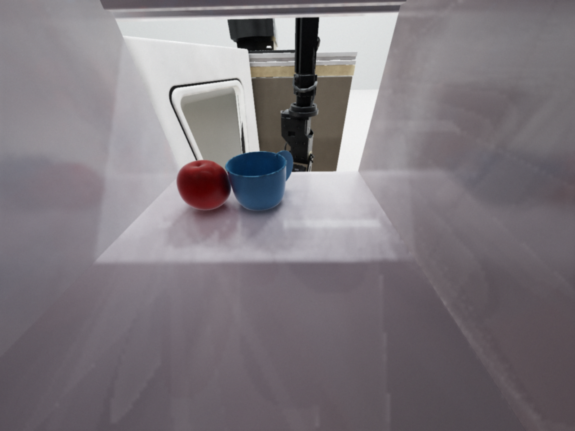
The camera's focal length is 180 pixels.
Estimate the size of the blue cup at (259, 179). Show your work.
Real size ~ 5.2 cm
Edge pixels: (230, 181), (287, 179)
Size in pixels = sqrt((287 - 230)**2 + (181 - 179)**2) = 57 px
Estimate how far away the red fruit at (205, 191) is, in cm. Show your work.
Real size ~ 4.6 cm
Edge pixels: (196, 160), (211, 209)
Size in pixels = sqrt((211 - 196)**2 + (209 - 160)**2) = 51 px
Distance from the camera = focal length * real size / size in pixels = 180 * 4.6 / 51 = 16.2 cm
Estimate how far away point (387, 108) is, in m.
0.166
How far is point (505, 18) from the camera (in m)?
0.075
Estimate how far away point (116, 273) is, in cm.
12.5
